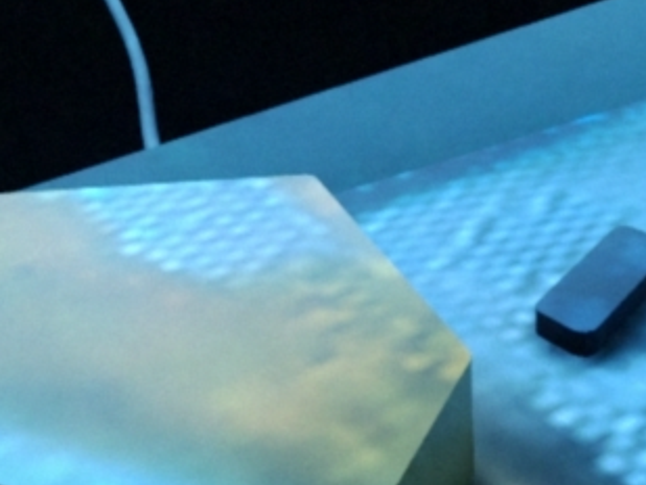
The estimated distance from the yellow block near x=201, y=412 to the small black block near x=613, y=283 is 0.06 m.
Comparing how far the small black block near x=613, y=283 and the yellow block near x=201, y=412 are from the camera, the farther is the small black block.
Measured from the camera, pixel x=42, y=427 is 0.13 m away.
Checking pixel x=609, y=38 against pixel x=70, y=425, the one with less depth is pixel x=70, y=425.
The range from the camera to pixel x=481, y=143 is 0.22 m.
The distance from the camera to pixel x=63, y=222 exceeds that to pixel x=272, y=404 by 0.04 m.
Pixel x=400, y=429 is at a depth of 0.12 m.
